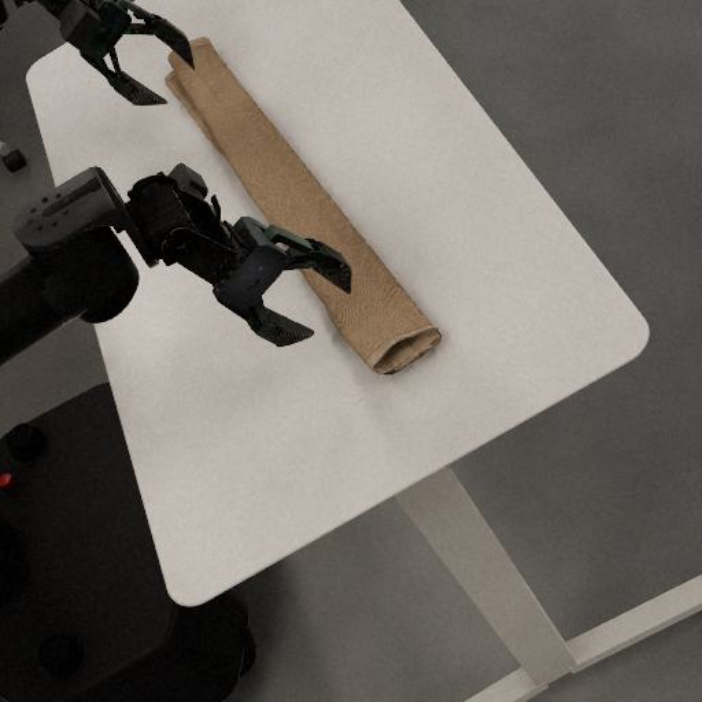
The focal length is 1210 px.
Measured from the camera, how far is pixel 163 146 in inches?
71.24

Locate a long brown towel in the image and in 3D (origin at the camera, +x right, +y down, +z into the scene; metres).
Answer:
(221, 98), at (-0.192, -0.375, 1.789)

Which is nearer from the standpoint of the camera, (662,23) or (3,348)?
(3,348)

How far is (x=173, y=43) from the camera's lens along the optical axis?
5.599 ft

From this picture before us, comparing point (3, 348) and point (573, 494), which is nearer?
point (3, 348)

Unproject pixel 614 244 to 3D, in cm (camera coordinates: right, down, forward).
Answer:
(52.5, -21.1, 239.9)

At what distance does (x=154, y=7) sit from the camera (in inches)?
80.99

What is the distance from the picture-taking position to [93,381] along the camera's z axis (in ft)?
9.041

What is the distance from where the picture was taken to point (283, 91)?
1.771 metres

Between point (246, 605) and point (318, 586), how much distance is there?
151 millimetres

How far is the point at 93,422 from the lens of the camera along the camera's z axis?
221.9 cm

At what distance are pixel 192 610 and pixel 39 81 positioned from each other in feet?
3.052

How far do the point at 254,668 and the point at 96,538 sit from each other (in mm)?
369

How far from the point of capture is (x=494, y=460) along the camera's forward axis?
7.241 feet

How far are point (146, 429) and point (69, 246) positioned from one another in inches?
16.21

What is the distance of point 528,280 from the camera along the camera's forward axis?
1.373 m

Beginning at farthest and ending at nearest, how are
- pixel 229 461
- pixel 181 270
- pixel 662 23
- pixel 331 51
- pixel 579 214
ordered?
pixel 662 23, pixel 579 214, pixel 331 51, pixel 181 270, pixel 229 461

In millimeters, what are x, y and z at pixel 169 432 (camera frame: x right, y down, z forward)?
(-219, 99, 1458)
